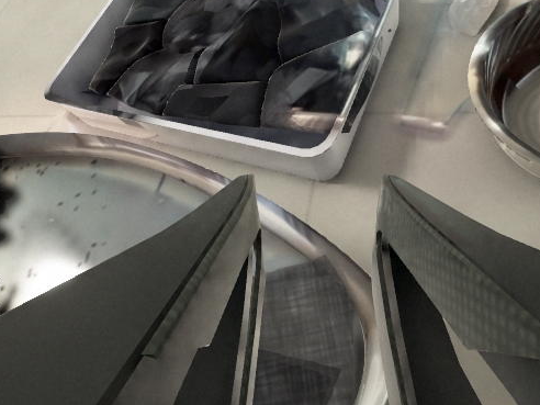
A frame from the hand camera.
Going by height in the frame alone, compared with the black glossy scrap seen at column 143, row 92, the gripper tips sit lower.
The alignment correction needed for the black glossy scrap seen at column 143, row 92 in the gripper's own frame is 0.154 m left and 0.108 m down.
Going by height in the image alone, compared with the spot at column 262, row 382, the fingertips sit higher.
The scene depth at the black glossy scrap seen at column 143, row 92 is 0.420 m.
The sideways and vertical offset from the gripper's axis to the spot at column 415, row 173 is 0.097 m right and 0.138 m down.
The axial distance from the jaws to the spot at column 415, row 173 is 0.220 m.
